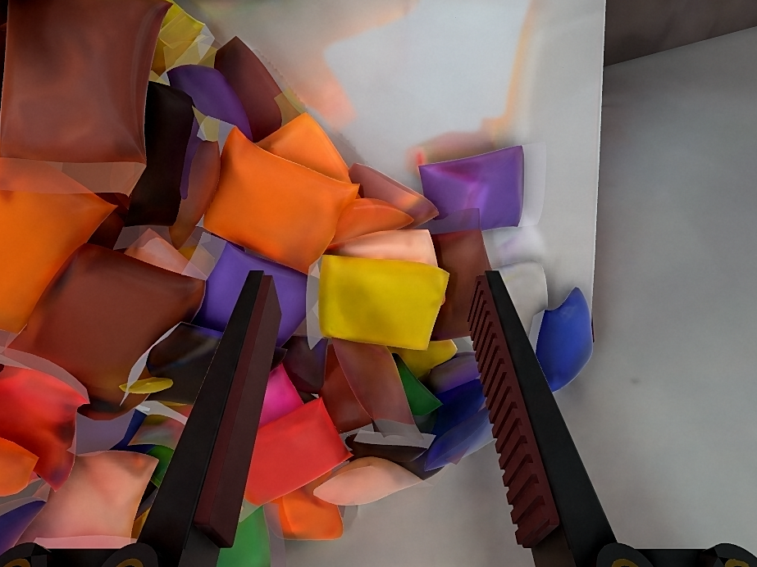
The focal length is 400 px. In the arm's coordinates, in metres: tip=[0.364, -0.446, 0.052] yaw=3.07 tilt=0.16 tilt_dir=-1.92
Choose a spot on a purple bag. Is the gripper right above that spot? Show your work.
Purple bag: pixel (519, 190)
Spot straight below the gripper: (368, 217)
Error right in the image ~ 0.082 m
Error up in the image ~ -0.003 m
Image right, in the arm's axes = (cos(yaw), sin(yaw)) = (cos(3.07), sin(3.07)) = (-0.997, 0.072)
Image up, in the arm's axes = (-sin(yaw), cos(yaw)) = (-0.072, -0.997)
Move = error right * image right + error up * image up = 0.082 * (-0.997, 0.072) + (-0.003) * (-0.072, -0.997) = (-0.082, 0.009) m
Goal = tip + move = (0.364, -0.446) + (-0.082, 0.009) = (0.282, -0.437) m
Length of the move = sqrt((-0.082)**2 + 0.009**2) = 0.082 m
Lined up (within 0.02 m)? 0.082 >= 0.02, so no
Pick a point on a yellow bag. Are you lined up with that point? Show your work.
Yellow bag: pixel (365, 315)
Spot straight below the gripper: (368, 217)
Error right in the image ~ -0.003 m
Error up in the image ~ -0.046 m
Image right, in the arm's axes = (cos(yaw), sin(yaw)) = (cos(3.07), sin(3.07)) = (-0.997, 0.072)
Image up, in the arm's axes = (-sin(yaw), cos(yaw)) = (-0.072, -0.997)
Move = error right * image right + error up * image up = -0.003 * (-0.997, 0.072) + (-0.046) * (-0.072, -0.997) = (0.006, 0.046) m
Goal = tip + move = (0.364, -0.446) + (0.006, 0.046) = (0.370, -0.400) m
Length of the move = sqrt(0.006**2 + 0.046**2) = 0.046 m
Lined up (within 0.02 m)? 0.046 >= 0.02, so no
